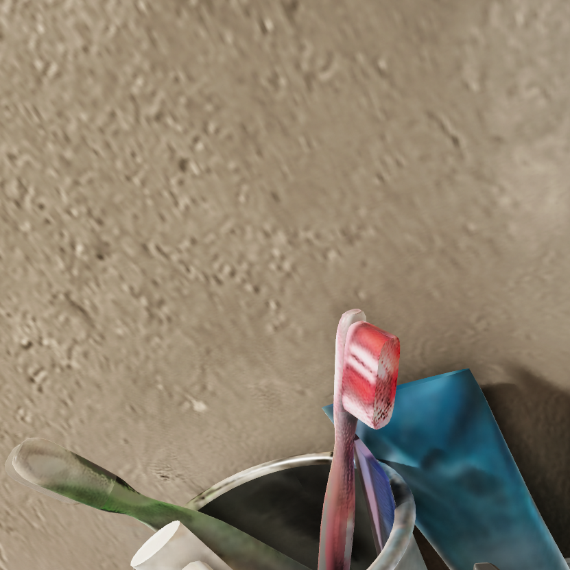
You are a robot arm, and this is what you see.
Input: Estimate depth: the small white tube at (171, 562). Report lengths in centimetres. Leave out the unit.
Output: 18.7
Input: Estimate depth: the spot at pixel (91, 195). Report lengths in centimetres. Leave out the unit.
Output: 17.6
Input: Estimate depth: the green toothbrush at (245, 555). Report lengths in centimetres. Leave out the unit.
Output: 20.6
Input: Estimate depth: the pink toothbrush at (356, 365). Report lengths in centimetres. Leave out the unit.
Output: 16.0
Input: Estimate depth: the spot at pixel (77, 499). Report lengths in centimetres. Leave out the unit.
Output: 18.0
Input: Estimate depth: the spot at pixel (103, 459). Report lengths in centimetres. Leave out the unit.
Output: 24.6
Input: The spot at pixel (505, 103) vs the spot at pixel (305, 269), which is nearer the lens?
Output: spot at pixel (505, 103)
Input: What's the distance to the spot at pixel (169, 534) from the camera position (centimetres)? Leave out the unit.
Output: 18.6
